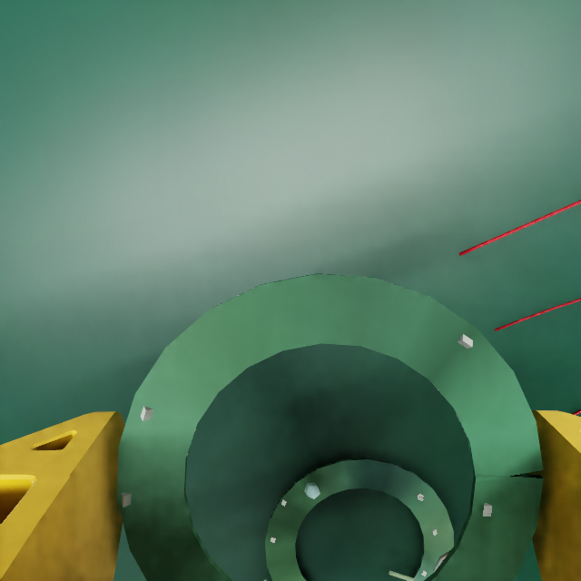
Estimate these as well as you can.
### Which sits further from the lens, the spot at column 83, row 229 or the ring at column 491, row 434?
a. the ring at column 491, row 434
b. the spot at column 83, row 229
b.

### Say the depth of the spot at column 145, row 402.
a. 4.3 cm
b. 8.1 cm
b.

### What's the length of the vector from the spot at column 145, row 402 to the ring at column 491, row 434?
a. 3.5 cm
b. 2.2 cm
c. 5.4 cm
c.

